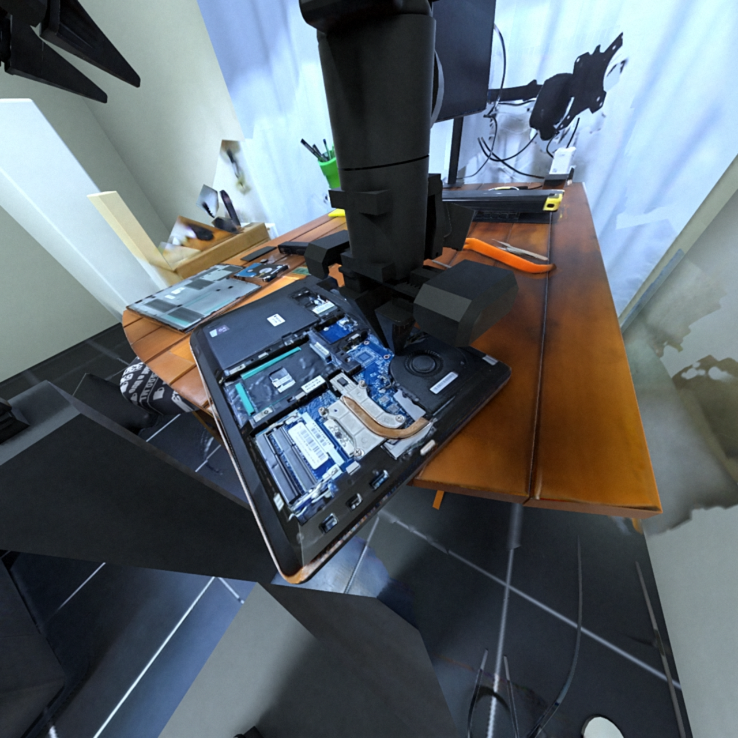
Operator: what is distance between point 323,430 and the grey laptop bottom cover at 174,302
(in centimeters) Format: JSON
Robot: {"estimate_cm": 46}
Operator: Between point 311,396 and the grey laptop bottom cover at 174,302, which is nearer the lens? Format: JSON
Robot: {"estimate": "point 311,396"}
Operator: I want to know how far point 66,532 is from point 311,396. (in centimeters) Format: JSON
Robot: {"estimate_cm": 39}
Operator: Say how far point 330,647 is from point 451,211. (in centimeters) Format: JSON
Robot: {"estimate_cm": 29}
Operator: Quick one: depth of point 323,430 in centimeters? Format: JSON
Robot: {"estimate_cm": 21}
